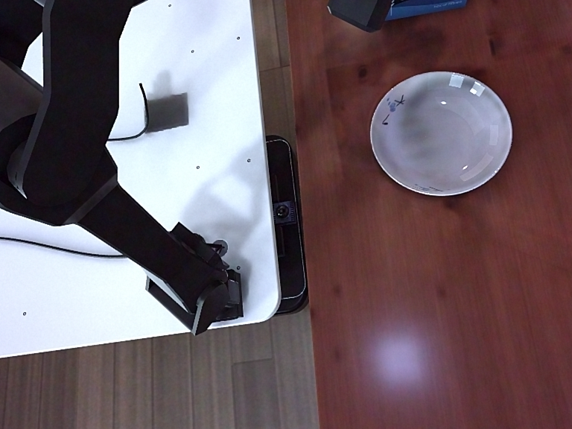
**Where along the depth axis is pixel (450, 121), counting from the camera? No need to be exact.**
22 inches.

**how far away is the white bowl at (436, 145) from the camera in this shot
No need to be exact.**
22 inches.

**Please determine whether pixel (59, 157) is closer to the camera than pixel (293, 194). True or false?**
True.

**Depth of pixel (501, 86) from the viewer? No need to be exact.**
22 inches.

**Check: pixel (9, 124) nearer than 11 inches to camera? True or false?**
True.

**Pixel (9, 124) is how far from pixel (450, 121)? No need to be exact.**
21 inches.

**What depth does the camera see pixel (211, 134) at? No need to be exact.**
26 inches.

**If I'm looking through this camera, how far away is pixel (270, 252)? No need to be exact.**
23 inches.

